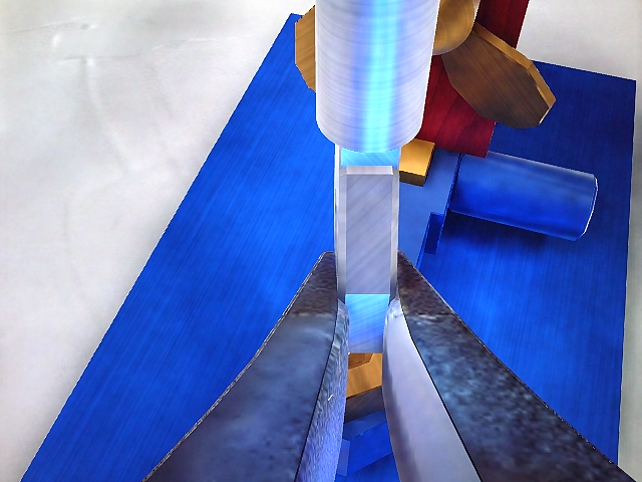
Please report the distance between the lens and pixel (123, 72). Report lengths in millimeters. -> Approximately 257 mm
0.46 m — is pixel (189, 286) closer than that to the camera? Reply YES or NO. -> YES
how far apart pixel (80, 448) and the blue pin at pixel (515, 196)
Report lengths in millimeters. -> Approximately 117 mm
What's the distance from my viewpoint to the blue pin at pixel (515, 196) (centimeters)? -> Approximately 17.5 cm
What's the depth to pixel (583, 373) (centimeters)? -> Approximately 17.3 cm
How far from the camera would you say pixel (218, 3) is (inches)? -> Approximately 11.2 in
